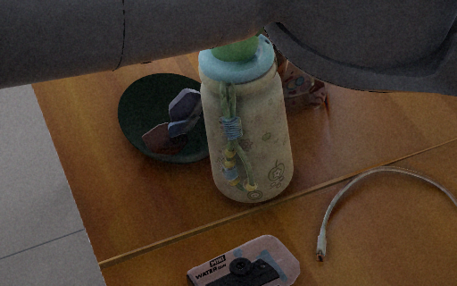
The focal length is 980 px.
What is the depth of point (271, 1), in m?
0.46
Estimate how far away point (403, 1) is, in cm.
44.7
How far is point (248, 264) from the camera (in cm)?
88.4
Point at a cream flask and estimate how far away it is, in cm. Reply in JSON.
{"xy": [261, 140], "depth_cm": 92.0}
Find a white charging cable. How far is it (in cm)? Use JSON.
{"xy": [322, 241], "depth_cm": 92.2}
